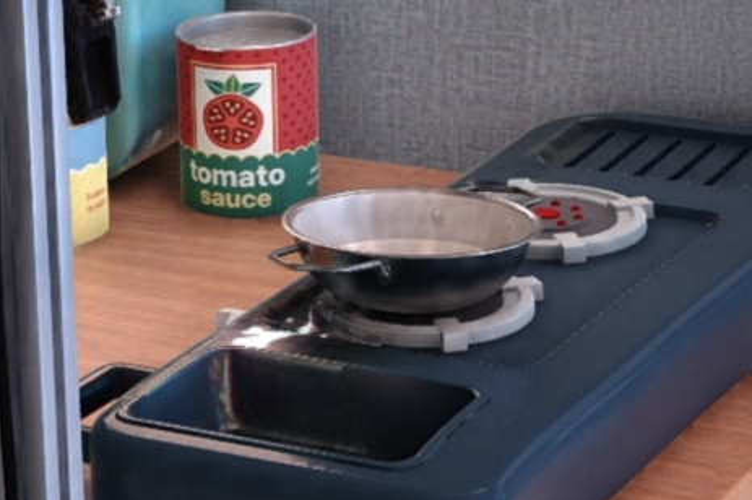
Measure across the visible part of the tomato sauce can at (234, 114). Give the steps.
Actual span: about 6.4 cm
Opposite edges: (178, 116), (318, 113)
Span in pixels = sqrt((318 - 178)^2 + (116 - 113)^2) = 140 px
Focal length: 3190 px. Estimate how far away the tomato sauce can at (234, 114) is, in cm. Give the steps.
Distance from the camera = focal length * actual span / span in pixels = 3190 * 6.4 / 140 = 145.8 cm
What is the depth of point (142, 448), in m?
1.090
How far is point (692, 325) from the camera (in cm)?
119.9
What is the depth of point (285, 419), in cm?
116.8
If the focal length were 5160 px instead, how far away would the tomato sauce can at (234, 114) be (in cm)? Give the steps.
Distance from the camera = focal length * actual span / span in pixels = 5160 * 6.4 / 140 = 235.9 cm
